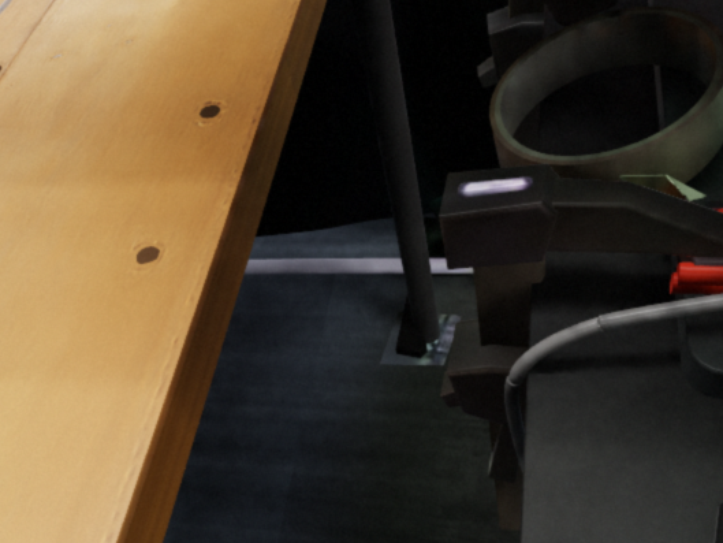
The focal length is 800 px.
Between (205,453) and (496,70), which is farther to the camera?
(205,453)

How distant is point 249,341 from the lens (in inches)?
53.16

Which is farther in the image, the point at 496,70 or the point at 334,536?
the point at 334,536

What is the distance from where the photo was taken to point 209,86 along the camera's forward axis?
34.9 centimetres

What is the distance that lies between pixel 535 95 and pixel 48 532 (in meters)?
0.236

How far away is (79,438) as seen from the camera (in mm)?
242

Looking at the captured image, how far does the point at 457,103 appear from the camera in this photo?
4.110 feet

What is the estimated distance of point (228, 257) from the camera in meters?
0.296

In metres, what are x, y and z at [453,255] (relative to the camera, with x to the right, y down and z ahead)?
(0.028, -0.005, 0.250)

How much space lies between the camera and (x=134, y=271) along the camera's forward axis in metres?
0.284

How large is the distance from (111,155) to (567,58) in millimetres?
189

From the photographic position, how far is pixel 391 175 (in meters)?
1.015

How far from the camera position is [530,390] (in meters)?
0.245

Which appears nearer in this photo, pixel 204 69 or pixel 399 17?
pixel 204 69

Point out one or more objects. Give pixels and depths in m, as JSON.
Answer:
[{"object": "circular ring", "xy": [663, 25], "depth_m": 0.296}]

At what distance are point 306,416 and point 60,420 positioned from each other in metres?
1.007

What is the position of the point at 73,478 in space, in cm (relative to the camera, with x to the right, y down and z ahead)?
(-8.4, 6.0, 23.3)

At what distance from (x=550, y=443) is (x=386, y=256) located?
1.191m
